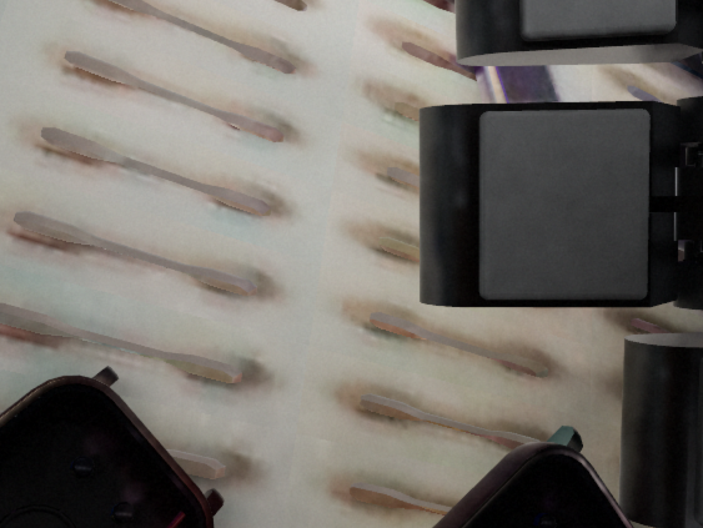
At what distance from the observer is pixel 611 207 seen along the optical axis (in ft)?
0.412

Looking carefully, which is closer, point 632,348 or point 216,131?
point 632,348

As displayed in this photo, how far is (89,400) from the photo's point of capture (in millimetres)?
142

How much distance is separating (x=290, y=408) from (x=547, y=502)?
4.7 centimetres

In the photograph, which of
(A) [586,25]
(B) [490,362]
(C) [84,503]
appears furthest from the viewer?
(B) [490,362]

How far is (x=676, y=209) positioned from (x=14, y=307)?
0.339 ft

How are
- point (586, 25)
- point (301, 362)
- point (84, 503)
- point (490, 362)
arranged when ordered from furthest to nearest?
point (490, 362), point (301, 362), point (84, 503), point (586, 25)

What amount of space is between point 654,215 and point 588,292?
0.015m

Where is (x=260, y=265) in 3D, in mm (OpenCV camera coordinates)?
(-17, 0, 171)

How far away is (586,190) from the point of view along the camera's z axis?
126mm

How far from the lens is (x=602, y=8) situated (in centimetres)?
12.0

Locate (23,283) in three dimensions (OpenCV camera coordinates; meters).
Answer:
(-0.053, 0.003, 0.149)

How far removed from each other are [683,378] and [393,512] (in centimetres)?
5.8

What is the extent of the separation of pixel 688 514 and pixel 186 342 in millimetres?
86

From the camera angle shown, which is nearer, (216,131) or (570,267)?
(570,267)

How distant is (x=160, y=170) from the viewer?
169 mm

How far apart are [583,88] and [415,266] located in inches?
3.08

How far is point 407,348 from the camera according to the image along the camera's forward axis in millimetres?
181

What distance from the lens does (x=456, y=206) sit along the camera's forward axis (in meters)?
0.130

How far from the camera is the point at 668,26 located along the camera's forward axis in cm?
11.9

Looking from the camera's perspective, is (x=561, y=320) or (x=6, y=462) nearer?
(x=6, y=462)

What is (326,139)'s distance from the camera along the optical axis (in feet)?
0.619

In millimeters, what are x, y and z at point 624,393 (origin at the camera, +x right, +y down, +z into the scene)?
(44, 21, 149)
